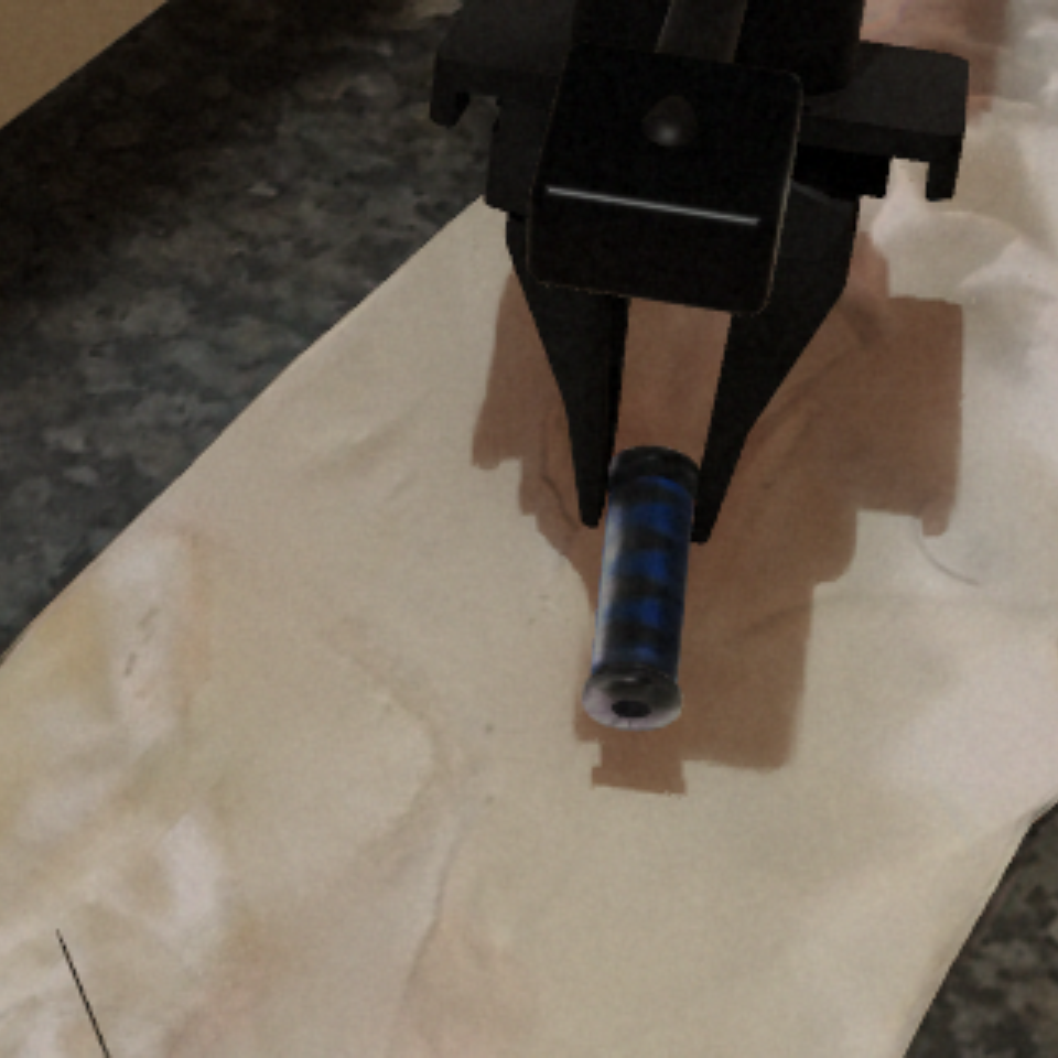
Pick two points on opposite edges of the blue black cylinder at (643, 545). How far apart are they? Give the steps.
Real span ≈ 6.1 cm
Edge pixels: (628, 730), (652, 446)
Span in the image = sqrt((652 - 628)^2 + (730 - 446)^2) = 285 px
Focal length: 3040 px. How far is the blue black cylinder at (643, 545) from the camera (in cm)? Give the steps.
Distance from the camera = focal length * real span / span in the image = 3040 * 6.1 / 285 = 65.1 cm
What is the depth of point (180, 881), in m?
0.633
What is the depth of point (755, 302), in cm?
51.3
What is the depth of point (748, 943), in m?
0.631
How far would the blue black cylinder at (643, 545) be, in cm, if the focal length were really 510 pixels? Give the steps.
Distance from the camera = focal length * real span / span in the image = 510 * 6.1 / 285 = 10.9 cm
